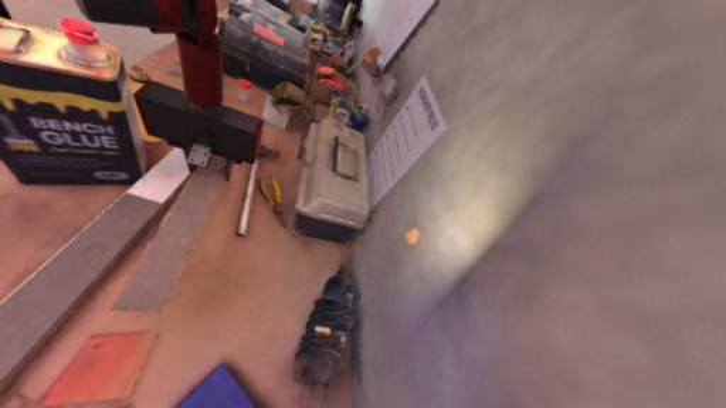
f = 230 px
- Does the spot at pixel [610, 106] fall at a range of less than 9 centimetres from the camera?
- no
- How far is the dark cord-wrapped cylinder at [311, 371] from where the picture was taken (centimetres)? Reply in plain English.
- Measured from the camera, the dark cord-wrapped cylinder at [311, 371] is 38.2 centimetres away.
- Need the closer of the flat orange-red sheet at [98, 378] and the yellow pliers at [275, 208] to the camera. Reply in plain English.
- Out of the flat orange-red sheet at [98, 378] and the yellow pliers at [275, 208], closest to the camera is the flat orange-red sheet.
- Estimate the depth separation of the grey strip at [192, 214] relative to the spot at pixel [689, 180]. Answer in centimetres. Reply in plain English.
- Along the depth axis, the grey strip at [192, 214] lies beyond the spot at pixel [689, 180] by 25.3 centimetres.
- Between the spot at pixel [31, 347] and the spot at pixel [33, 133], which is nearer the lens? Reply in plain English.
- Of the spot at pixel [31, 347] and the spot at pixel [33, 133], the one nearer the lens is the spot at pixel [31, 347].
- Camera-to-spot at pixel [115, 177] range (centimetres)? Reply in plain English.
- Looking through the camera, the spot at pixel [115, 177] is about 45.8 centimetres away.
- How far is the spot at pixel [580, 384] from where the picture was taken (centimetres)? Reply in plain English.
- The spot at pixel [580, 384] lies at roughly 17.2 centimetres from the camera.
